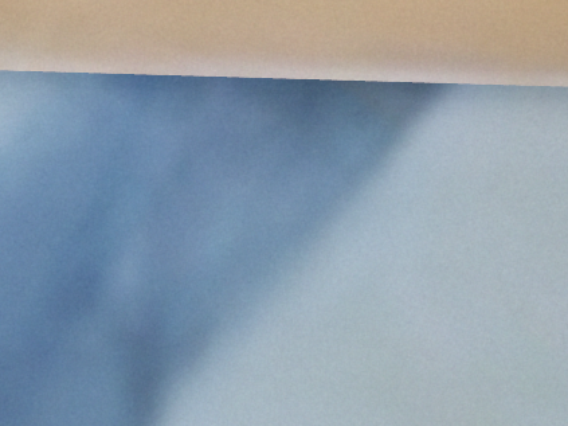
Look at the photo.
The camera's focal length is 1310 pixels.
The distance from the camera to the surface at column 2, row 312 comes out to 22 centimetres.
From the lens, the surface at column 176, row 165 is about 22 centimetres away.
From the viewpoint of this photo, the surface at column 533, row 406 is 23 centimetres away.
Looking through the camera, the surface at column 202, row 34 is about 20 centimetres away.
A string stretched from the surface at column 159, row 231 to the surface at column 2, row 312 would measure 3 centimetres.
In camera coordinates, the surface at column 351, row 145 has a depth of 22 centimetres.
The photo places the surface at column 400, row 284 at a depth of 23 centimetres.
